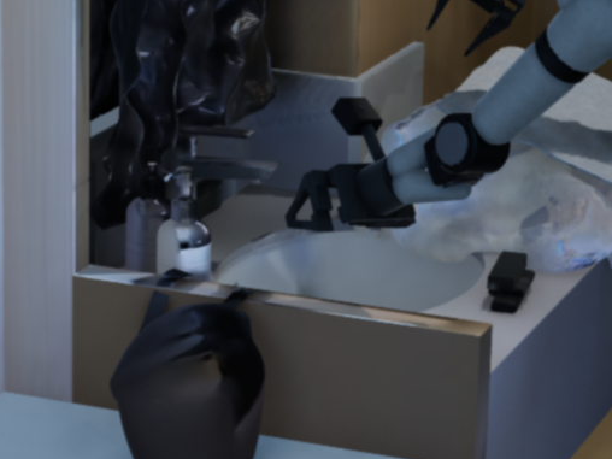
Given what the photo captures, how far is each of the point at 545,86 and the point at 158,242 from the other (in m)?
0.524

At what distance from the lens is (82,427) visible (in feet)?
9.744

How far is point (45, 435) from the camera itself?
9.654ft

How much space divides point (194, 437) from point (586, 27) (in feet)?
1.890

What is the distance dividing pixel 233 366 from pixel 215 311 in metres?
0.081

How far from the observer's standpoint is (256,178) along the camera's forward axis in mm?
3223

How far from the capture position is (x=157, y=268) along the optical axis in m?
3.026

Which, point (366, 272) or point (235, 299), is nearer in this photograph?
point (235, 299)

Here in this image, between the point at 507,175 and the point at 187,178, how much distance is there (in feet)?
1.738

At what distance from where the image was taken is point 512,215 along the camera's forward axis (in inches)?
131.89

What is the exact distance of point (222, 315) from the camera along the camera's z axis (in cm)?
284.6

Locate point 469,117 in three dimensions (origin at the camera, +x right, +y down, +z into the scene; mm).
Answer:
(171, -117, 2806)

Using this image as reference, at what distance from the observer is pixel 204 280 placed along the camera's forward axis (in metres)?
3.017

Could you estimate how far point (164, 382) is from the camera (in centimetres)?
276.1

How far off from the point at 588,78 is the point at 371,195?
2.416ft

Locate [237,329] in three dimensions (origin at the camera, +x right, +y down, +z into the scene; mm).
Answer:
(-72, 106, 2843)

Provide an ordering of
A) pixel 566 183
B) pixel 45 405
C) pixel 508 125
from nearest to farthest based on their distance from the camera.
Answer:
pixel 508 125 → pixel 45 405 → pixel 566 183

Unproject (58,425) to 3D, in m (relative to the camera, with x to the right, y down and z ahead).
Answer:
(-0.275, 0.218, 2.972)

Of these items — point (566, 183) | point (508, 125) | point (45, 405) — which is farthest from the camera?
point (566, 183)

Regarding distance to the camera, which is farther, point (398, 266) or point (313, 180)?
point (398, 266)

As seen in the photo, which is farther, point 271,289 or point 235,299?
point 271,289

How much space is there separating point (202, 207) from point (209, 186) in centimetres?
3.0

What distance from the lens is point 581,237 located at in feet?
10.605
